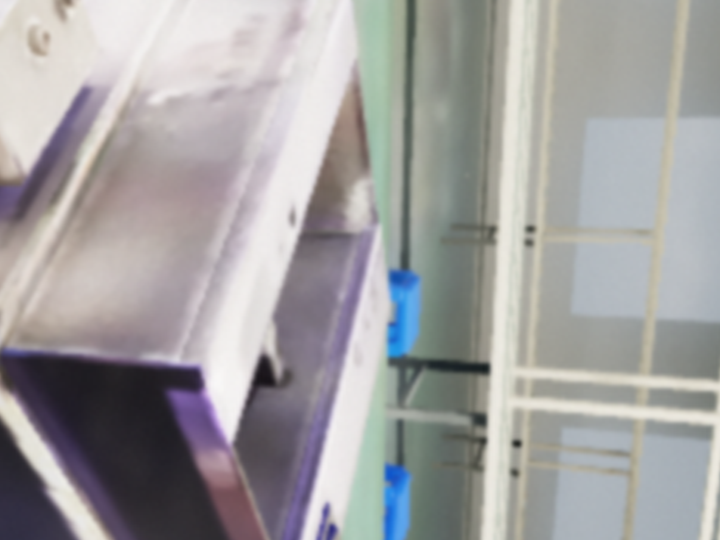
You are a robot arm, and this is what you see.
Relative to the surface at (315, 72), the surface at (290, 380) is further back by 0.045 m.
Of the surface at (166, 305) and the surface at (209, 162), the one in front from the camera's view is the surface at (166, 305).
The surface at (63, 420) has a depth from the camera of 0.163 m.
